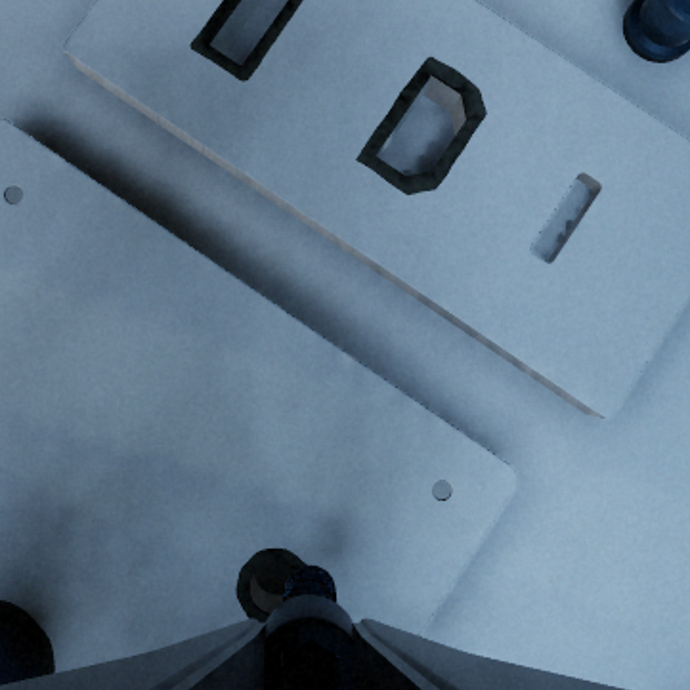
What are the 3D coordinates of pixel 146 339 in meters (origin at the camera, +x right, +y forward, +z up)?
(-0.034, 0.117, 0.001)

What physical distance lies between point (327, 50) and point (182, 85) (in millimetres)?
27

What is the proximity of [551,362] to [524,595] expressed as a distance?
0.043 m

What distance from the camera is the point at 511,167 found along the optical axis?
121mm

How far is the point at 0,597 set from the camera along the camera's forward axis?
0.380 ft

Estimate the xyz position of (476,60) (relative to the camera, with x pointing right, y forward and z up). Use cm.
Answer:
(2.3, 12.1, 5.1)

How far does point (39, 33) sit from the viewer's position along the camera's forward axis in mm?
126

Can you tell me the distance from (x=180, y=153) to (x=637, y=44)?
0.288 feet

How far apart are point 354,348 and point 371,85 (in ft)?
0.156

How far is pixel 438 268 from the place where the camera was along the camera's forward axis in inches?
4.74

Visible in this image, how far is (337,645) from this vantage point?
83 mm

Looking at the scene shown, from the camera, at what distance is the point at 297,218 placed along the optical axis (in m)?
0.128

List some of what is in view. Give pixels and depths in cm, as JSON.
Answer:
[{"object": "small blue stepped cylinder", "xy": [650, 20], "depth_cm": 12.4}]

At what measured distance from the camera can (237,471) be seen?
11.8 centimetres

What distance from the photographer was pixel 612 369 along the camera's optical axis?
0.399 feet
